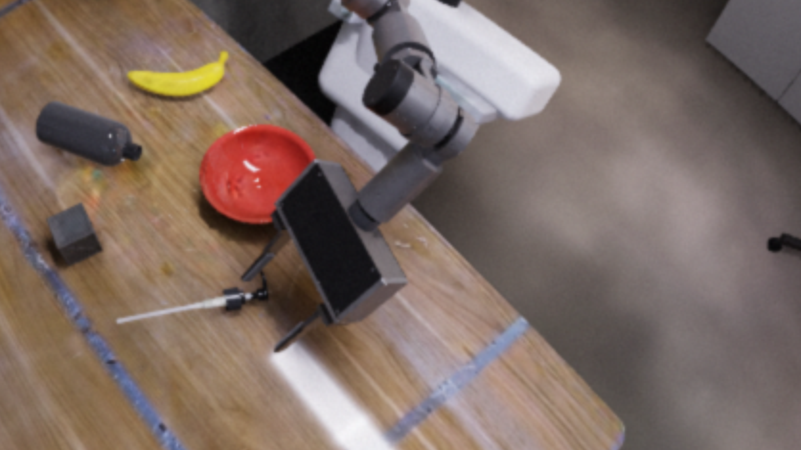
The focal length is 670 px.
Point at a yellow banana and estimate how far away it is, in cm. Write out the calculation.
Location: (160, 85)
Edges: (138, 87), (224, 69)
Size in pixels = √((224 - 138)² + (87 - 69)²) = 88 px
True size ≈ 14.0 cm
Depth = focal length × true size / size in pixels = 670 × 14.0 / 88 = 106.6 cm
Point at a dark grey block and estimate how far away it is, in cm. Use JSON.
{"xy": [75, 242], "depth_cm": 85.8}
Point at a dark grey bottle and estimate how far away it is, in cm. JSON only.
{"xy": [112, 148], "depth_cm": 92.4}
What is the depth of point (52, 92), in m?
1.05
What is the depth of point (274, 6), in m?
2.02
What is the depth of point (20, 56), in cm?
108.7
